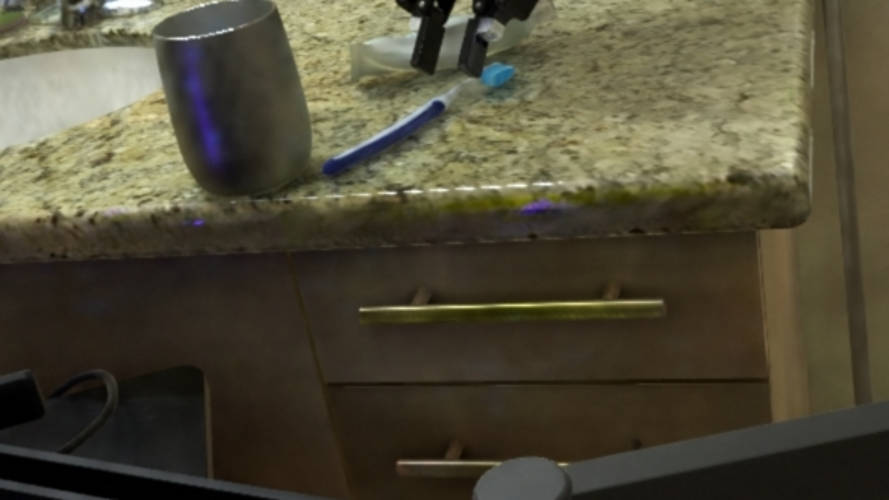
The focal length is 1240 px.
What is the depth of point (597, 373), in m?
0.812
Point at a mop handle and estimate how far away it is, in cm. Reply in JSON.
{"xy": [860, 364], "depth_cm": 121.8}
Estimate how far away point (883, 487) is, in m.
0.309
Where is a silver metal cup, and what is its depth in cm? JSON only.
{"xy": [226, 129], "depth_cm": 75.9}
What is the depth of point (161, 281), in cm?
86.1
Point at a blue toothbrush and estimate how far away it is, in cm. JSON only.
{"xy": [497, 71], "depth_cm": 89.2}
